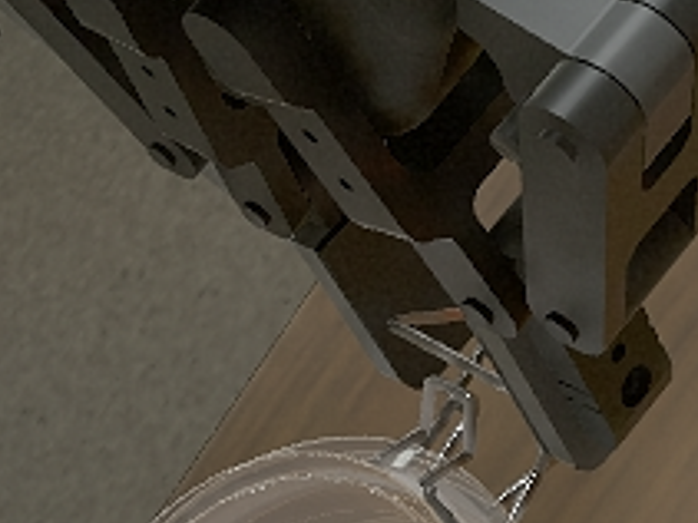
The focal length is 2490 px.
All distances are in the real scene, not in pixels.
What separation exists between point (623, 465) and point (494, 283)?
135mm

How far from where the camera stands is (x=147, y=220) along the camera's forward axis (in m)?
1.86

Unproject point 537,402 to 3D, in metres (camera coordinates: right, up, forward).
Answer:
(0.027, -0.020, 0.355)

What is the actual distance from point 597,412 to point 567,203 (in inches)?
2.79

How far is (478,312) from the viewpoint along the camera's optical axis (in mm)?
334

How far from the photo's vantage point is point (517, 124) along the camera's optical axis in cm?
28.8

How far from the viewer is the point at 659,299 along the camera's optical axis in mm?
469

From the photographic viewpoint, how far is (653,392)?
1.185 feet

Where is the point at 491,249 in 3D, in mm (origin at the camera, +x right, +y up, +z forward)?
(19, 1, 327)

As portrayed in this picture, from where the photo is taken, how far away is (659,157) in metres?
0.30

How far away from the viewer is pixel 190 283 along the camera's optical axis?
1804mm

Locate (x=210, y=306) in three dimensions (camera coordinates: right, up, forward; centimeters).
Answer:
(-9.9, -3.2, 178.2)

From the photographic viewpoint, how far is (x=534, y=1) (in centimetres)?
28.1

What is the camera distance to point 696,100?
0.950ft

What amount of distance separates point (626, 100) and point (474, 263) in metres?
0.06
